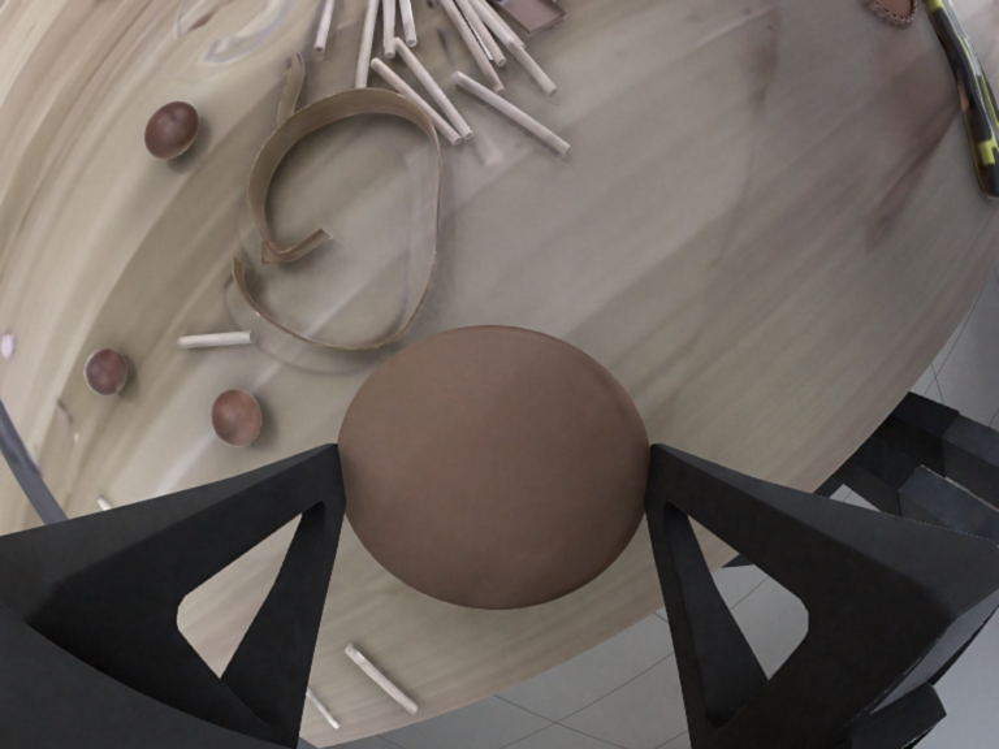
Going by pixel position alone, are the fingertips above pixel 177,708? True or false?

true

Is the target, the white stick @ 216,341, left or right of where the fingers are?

left

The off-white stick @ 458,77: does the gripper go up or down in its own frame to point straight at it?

up

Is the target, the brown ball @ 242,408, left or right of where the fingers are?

left

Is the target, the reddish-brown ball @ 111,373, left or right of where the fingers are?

left

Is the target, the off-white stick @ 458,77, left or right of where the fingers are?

left

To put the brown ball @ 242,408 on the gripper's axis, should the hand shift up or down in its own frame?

down

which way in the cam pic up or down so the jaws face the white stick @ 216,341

up

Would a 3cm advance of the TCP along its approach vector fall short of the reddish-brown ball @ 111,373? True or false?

true

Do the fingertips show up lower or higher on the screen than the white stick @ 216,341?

lower

